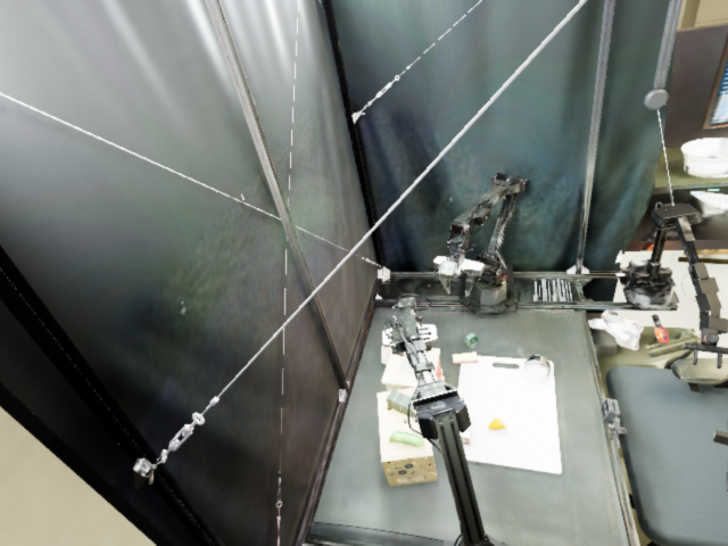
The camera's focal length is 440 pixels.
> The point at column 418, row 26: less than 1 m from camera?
No.
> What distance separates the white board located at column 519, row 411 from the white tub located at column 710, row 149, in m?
1.32 m
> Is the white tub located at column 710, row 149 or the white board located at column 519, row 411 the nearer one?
The white board, I think.
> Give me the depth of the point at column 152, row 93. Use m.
The camera is 0.65 m from the point at column 152, row 93.
